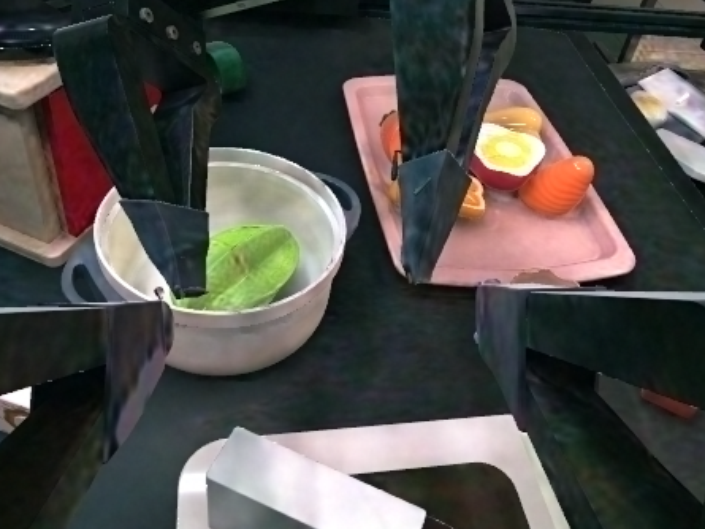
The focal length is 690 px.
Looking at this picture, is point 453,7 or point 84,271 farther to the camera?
point 84,271

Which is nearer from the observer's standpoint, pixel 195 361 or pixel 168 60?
pixel 168 60

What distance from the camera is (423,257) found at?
0.163 meters

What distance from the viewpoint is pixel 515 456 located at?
11.10 inches

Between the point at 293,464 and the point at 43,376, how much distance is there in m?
0.144

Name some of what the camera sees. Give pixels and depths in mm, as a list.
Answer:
- toy food (510,159): 442 mm

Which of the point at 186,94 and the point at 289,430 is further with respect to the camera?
the point at 289,430

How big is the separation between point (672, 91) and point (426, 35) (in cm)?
89.3

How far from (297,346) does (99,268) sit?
3.83 inches

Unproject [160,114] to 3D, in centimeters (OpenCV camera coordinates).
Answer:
(-6.0, -4.7, 21.2)

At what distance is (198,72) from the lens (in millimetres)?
215

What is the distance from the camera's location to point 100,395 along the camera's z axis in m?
0.115

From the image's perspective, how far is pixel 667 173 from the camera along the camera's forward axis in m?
0.500

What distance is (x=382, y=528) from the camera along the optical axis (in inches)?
8.50

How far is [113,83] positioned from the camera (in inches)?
7.02

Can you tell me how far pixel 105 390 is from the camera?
11.2 cm

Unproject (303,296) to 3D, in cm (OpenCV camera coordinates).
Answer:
(-2.1, 1.4, 29.9)

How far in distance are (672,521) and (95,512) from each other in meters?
0.246
